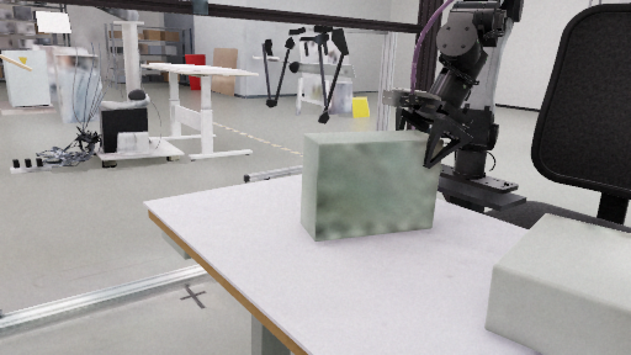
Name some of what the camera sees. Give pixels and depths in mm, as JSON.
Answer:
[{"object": "grey-green box", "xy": [355, 205], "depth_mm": 676}]

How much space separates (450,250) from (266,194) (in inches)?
14.89

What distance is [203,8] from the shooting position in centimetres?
143.5

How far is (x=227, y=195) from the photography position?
0.863 meters

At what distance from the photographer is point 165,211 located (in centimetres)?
76.7

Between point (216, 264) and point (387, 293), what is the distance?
0.229 meters

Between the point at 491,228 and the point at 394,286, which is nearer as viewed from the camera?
the point at 394,286

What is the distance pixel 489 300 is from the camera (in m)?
0.461

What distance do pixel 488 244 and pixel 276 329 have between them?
1.246 feet

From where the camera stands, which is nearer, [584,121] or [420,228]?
[420,228]

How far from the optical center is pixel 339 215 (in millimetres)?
671

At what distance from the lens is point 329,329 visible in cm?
46.5

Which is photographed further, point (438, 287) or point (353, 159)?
point (353, 159)

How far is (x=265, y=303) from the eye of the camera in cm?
50.7

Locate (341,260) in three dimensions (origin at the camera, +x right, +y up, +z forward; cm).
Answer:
(3.7, -11.7, 61.9)

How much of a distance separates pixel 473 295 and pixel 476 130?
0.436 m

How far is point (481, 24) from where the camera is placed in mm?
697

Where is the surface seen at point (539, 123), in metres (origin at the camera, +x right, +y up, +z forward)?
(0.686, 0.164, 1.351)
